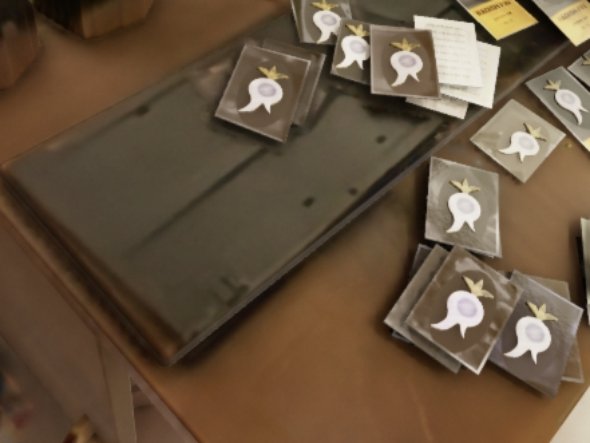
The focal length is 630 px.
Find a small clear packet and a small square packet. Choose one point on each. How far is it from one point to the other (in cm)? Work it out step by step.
Small clear packet: pixel (476, 197), depth ~ 35.6 cm
Small square packet: pixel (400, 66), depth ~ 36.7 cm
Difference in the image plane ~ 8.7 cm
Depth difference = 36.7 - 35.6 = 1.1 cm
Distance = sqrt(difference in the image plane**2 + depth difference**2) = sqrt(8.7**2 + 1.1**2) = 8.8 cm
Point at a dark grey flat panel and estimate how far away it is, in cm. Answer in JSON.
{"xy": [151, 220], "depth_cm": 30.0}
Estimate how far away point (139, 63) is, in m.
0.374
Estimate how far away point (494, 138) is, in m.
0.396
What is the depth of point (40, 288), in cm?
41.4
